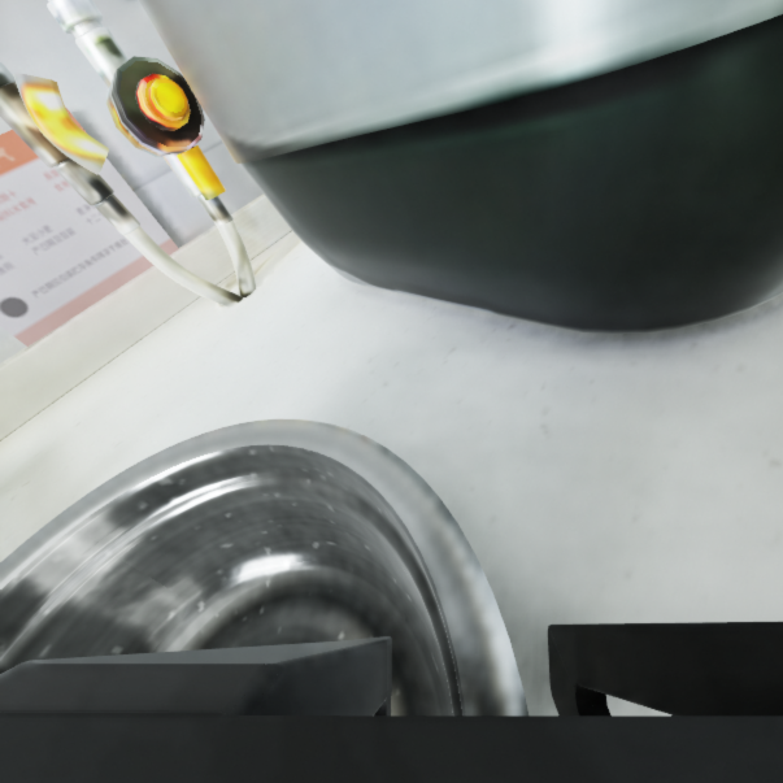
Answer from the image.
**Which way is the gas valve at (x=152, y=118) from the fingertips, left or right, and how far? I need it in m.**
0.213 meters to the left

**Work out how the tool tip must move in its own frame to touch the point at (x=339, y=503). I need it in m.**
0.036 meters to the left / 0.033 meters up / 0.028 meters forward

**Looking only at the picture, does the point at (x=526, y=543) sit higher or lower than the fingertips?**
higher

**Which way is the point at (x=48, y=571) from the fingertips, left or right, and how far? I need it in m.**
0.133 meters to the left

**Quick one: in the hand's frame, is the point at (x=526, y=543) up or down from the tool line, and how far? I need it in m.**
0.017 meters up

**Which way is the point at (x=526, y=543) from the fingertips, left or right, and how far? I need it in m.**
0.026 meters to the right

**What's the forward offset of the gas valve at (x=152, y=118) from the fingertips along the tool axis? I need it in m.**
0.165 meters

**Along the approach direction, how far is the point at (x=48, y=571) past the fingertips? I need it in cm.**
3.9 centimeters

